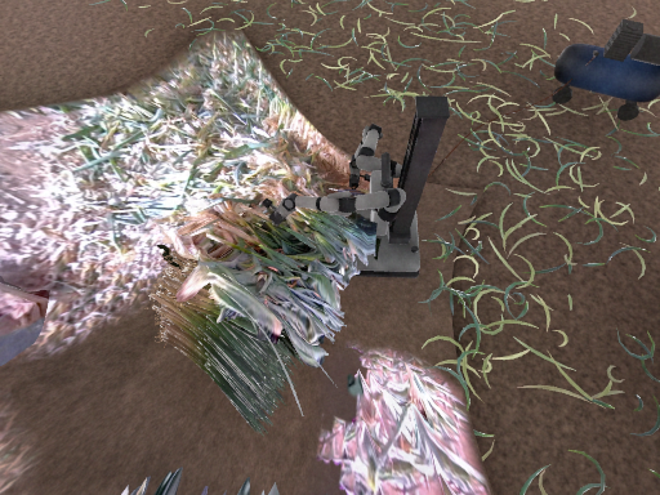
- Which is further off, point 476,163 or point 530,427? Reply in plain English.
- Given point 476,163 and point 530,427, the farther one from the lens is point 476,163.
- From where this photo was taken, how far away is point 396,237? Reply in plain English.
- The photo places point 396,237 at a depth of 2.39 metres.
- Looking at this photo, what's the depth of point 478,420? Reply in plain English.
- In camera coordinates, point 478,420 has a depth of 2.17 metres.
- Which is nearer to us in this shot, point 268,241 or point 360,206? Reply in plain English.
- Weighing point 268,241 against point 360,206 for camera distance, the nearer is point 360,206.
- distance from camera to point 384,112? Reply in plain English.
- The range from the camera to point 384,112 is 3.24 metres.
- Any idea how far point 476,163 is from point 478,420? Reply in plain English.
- A string stretched from point 476,163 to point 478,420 would measure 1.80 metres.
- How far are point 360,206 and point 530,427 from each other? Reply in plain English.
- In the real scene, point 360,206 and point 530,427 are separated by 1.53 metres, point to point.
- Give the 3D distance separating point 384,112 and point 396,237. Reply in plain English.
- The real-world distance between point 384,112 and point 396,237 is approximately 1.34 metres.
